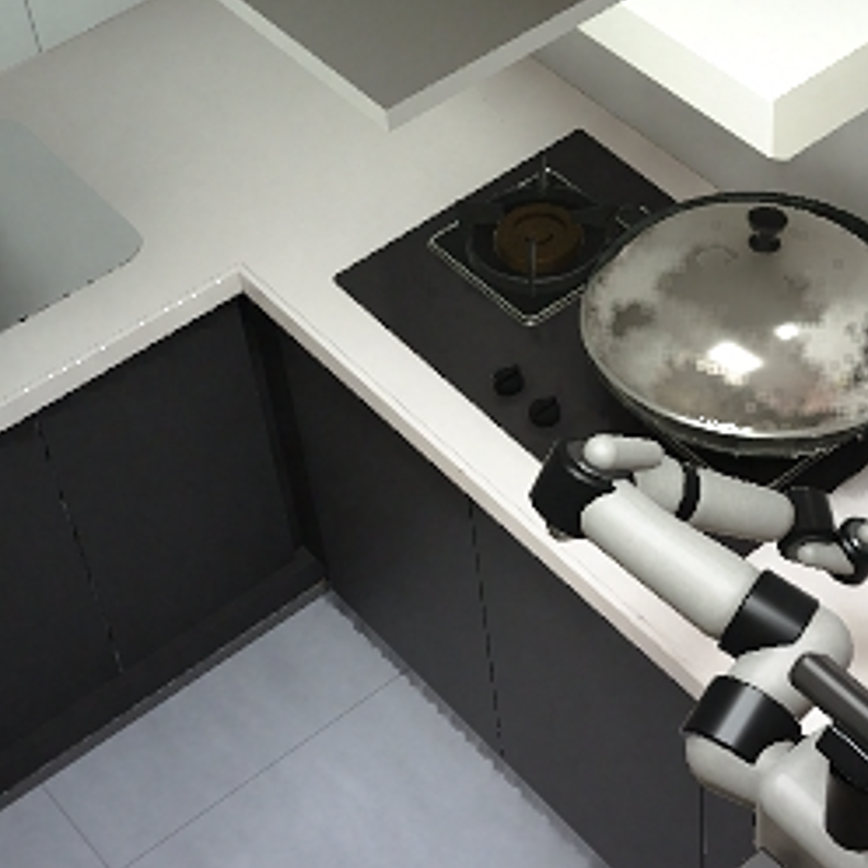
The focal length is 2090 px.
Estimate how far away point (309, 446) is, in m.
3.17
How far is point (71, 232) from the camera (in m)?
3.02
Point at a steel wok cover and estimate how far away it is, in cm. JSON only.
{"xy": [841, 330], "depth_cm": 238.9}
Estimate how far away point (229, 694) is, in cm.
344.2
